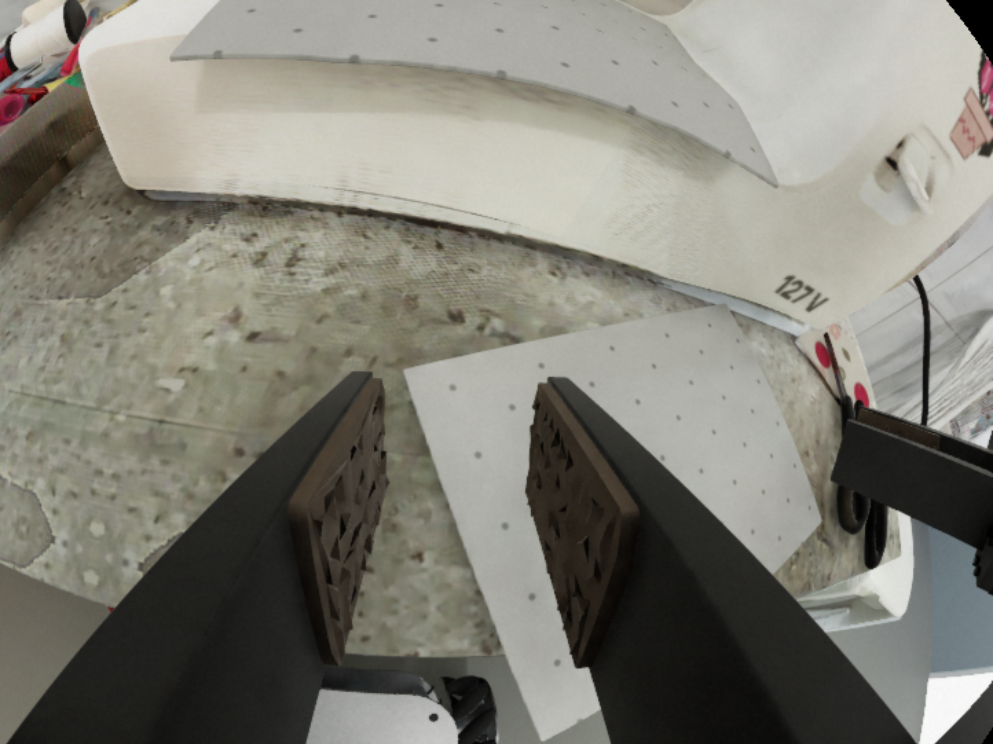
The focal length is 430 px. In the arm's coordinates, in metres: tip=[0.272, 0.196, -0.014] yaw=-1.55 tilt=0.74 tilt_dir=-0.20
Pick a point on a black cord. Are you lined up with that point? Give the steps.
Black cord: at (927, 384)
Spot straight below the gripper: (425, 481)
Offset right in the picture: about 0.302 m
Offset up in the picture: about 0.048 m
Picture right, in the arm's axes = (cos(yaw), sin(yaw)) = (cos(-1.55), sin(-1.55)) = (0.021, -1.000)
Picture up, in the arm's axes = (-sin(yaw), cos(yaw)) = (1.000, 0.021)
Move = offset right * picture right + offset up * picture up = 0.302 * (0.021, -1.000) + 0.048 * (1.000, 0.021) = (0.054, -0.301) m
New position = tip + move = (0.272, 0.196) + (0.054, -0.301) = (0.326, -0.105) m
Distance to move = sqrt(0.054^2 + (-0.301)^2) = 0.306 m
Lined up (within 0.02 m)? 0.306 >= 0.02, so no
